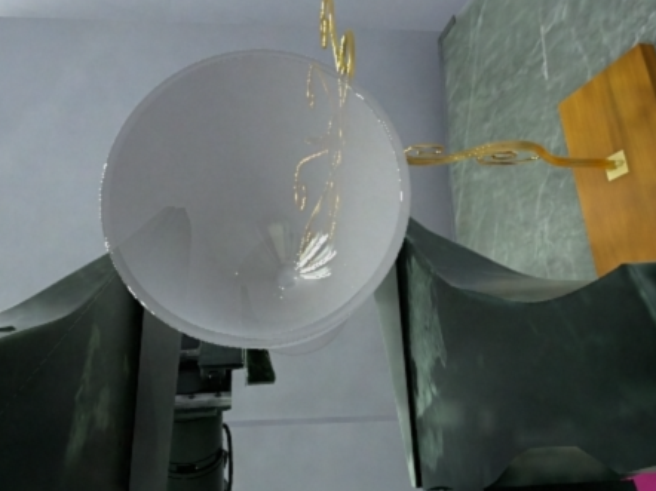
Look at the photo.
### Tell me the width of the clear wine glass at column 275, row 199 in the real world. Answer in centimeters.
My estimate is 5.2 centimetres.

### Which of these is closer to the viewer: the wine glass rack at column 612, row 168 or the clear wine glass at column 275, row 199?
It looks like the clear wine glass is nearer.

